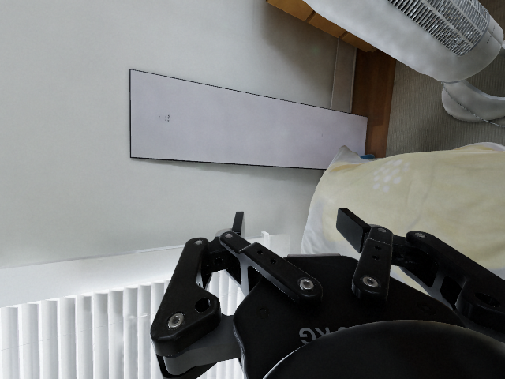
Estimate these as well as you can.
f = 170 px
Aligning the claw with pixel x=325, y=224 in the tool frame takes 16 centimeters right and 16 centimeters down.
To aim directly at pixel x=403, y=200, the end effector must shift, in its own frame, down.
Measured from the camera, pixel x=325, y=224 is 46 centimeters away.
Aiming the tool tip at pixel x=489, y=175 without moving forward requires 29 centimeters right and 2 centimeters up.
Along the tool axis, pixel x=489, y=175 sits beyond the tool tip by 8 centimeters.
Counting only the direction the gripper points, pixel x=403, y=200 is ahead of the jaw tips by 13 centimeters.
